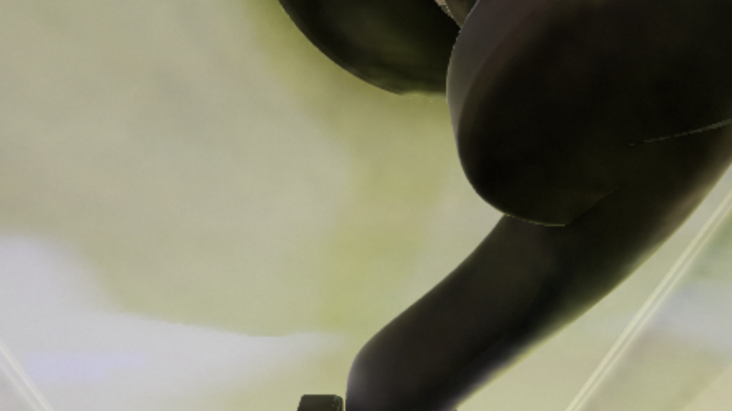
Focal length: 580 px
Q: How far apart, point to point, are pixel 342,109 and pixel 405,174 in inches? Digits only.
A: 0.8
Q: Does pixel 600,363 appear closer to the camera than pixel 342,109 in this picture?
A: Nope
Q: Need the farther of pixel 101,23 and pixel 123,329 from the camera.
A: pixel 123,329
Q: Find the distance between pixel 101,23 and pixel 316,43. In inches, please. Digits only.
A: 1.3
